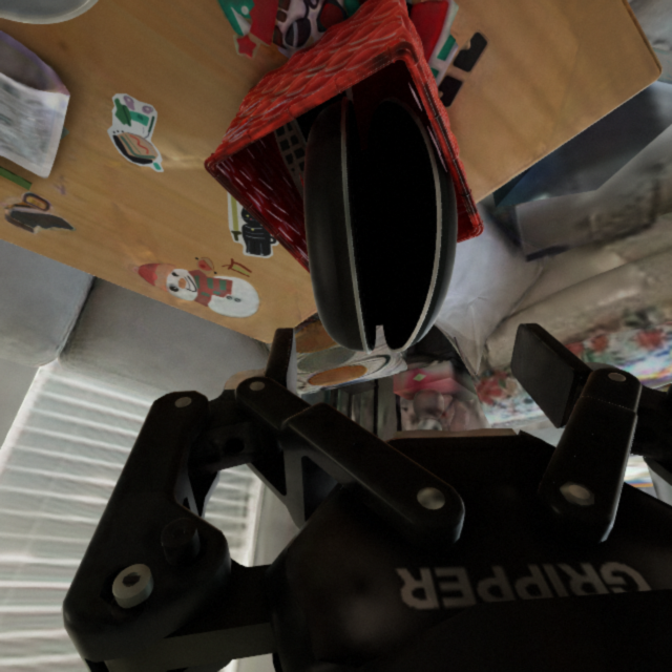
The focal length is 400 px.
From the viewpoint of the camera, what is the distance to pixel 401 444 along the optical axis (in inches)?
3.60

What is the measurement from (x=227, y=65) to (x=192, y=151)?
0.261 ft

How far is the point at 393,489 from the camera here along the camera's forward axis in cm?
7.1

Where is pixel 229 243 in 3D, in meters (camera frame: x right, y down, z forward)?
(-0.111, -0.097, 0.417)

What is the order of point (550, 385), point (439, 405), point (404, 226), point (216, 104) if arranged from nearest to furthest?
1. point (550, 385)
2. point (404, 226)
3. point (216, 104)
4. point (439, 405)

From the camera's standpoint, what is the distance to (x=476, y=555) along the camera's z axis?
6.6 cm

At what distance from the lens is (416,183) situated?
27.6 centimetres

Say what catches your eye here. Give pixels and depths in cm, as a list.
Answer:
- black case [396,274]: 26.0 cm

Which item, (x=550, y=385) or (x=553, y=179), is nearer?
(x=550, y=385)

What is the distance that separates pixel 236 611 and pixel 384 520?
0.028 metres

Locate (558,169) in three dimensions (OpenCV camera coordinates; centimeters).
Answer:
(45.4, -34.0, 81.6)

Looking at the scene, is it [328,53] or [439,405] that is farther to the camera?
[439,405]

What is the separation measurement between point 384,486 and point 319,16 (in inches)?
10.80

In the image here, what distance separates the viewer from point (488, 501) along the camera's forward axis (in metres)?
0.077

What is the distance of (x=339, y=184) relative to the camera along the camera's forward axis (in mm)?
211

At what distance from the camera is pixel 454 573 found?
64 mm

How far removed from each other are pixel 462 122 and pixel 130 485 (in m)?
0.308

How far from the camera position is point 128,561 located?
64 millimetres
